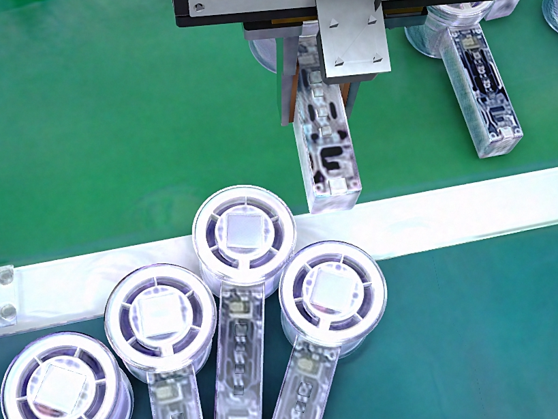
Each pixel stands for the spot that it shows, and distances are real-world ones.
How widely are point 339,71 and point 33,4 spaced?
363 mm

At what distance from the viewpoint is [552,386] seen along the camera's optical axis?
0.413 metres

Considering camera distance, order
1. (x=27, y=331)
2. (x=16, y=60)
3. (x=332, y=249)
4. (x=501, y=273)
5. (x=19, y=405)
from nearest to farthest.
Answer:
(x=19, y=405) → (x=332, y=249) → (x=27, y=331) → (x=501, y=273) → (x=16, y=60)

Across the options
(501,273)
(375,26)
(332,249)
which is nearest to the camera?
(375,26)

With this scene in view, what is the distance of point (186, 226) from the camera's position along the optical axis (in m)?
0.464

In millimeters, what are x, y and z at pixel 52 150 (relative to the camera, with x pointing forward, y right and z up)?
(488, -157, 41)

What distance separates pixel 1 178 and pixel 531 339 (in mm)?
361

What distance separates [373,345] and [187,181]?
0.168 m

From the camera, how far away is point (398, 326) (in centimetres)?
42.7

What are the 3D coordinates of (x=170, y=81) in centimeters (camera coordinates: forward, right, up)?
(52.4, -8.1, 9.5)

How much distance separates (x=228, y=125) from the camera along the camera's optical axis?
506 millimetres

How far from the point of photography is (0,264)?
44.4cm

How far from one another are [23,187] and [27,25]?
147 millimetres

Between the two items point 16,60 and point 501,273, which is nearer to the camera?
point 501,273

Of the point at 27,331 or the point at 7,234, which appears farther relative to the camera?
the point at 7,234

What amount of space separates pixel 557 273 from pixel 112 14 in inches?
15.00

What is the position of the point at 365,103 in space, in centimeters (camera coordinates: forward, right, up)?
(52.3, 6.4, 7.9)

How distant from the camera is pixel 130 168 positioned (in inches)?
19.05

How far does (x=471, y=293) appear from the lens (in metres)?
0.441

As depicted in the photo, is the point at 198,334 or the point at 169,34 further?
the point at 169,34

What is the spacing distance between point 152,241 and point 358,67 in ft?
0.724

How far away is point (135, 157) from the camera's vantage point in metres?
0.489

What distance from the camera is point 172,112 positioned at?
1.671 ft
